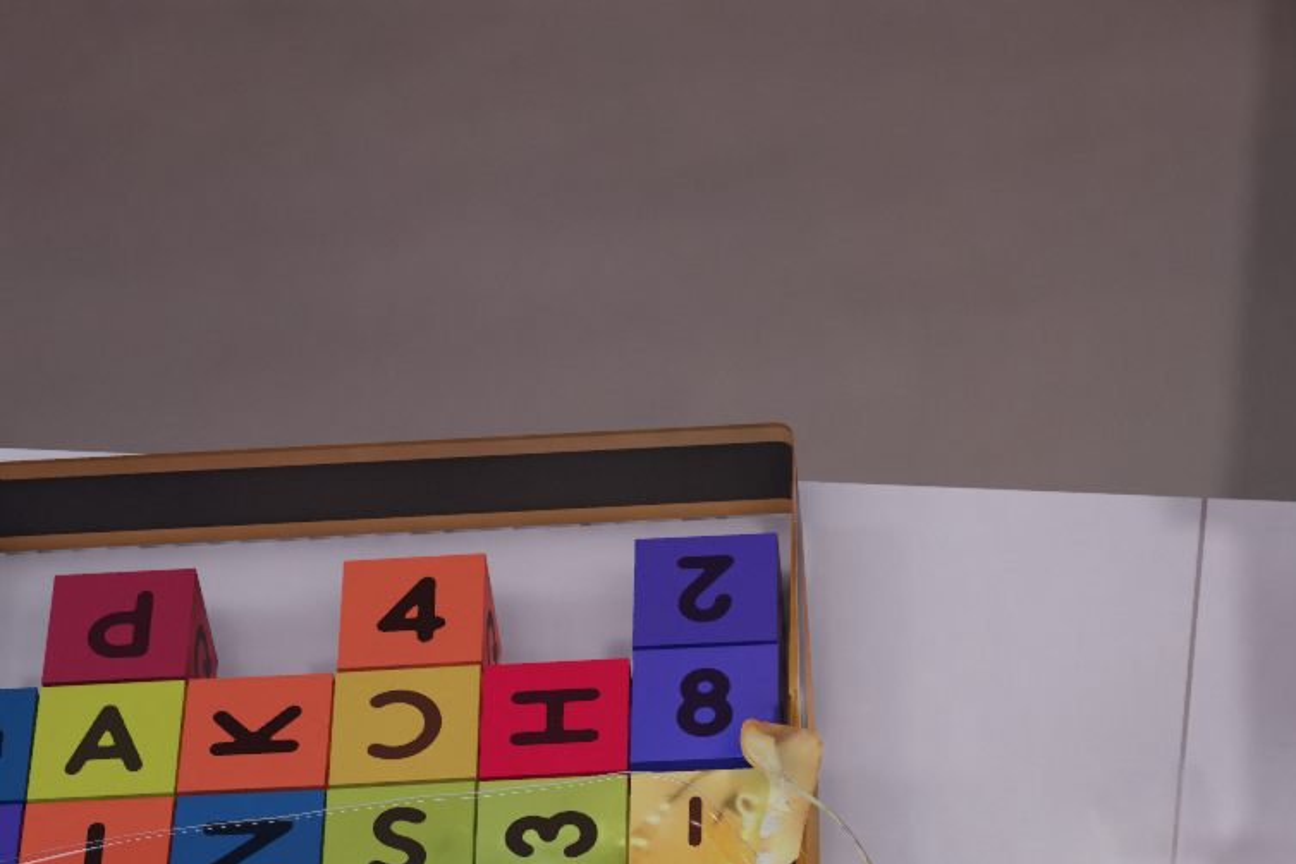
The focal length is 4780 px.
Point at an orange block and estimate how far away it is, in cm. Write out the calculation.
Position in the image: (394, 617)
Opposite edges: (340, 613), (494, 613)
Apparent size = 494 − 340 = 154 px
Actual size ≈ 5.5 cm
Depth = focal length × actual size / apparent size = 4780 × 5.5 / 154 = 170.7 cm
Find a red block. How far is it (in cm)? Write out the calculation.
Position in the image: (176, 639)
Opposite edges: (48, 628), (209, 626)
Apparent size = √((209 − 48)² + (628 − 626)²) = 161 px
Actual size ≈ 5.7 cm
Depth = focal length × actual size / apparent size = 4780 × 5.7 / 161 = 169.2 cm
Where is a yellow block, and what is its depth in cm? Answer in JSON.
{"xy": [397, 708], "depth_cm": 160.2}
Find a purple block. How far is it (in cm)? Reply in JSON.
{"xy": [671, 596], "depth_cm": 162.8}
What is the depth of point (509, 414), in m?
2.799
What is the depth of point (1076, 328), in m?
2.821
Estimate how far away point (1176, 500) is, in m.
1.716
